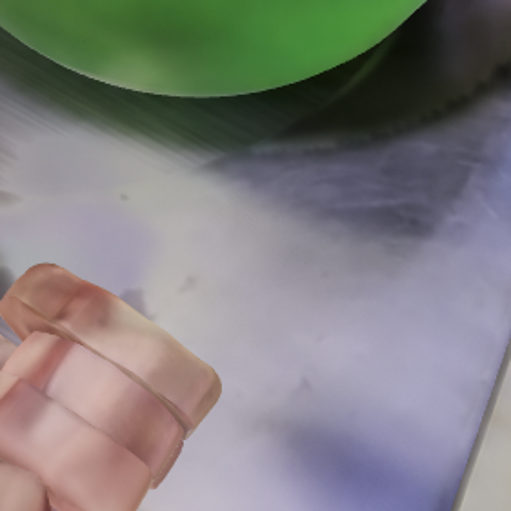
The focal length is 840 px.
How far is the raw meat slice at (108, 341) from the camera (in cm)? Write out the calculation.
True size: about 6.8 cm
Endpoints: (13, 283), (214, 407)
Size in the image = sqrt((214 - 13)^2 + (407 - 283)^2) = 236 px
Depth = focal length * true size / size in the image = 840 * 6.8 / 236 = 24.2 cm
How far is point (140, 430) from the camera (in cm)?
23.5
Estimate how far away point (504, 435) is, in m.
0.29
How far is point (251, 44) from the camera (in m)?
0.30
